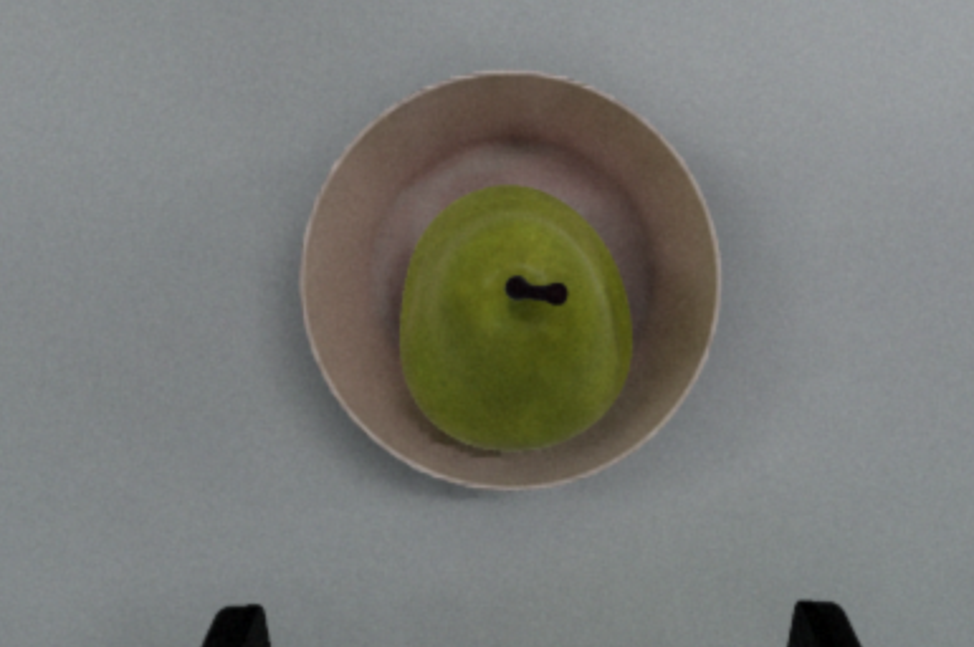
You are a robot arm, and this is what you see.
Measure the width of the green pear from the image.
0.067 m
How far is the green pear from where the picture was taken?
0.179 m
